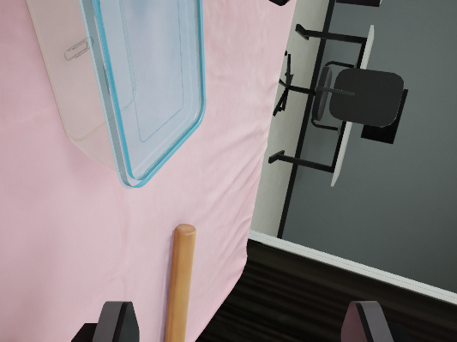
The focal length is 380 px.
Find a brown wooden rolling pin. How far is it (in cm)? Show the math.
Pixel: (178, 267)
Edge pixels: (169, 282), (191, 284)
Apparent size = sqrt((191 - 169)^2 + (284 - 282)^2) = 22 px
Physical size: about 2.8 cm
Distance from the camera = focal length * physical size / apparent size = 380 * 2.8 / 22 = 48.4 cm
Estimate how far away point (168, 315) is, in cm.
51.5
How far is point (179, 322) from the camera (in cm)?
51.3
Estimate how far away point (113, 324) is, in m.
0.10
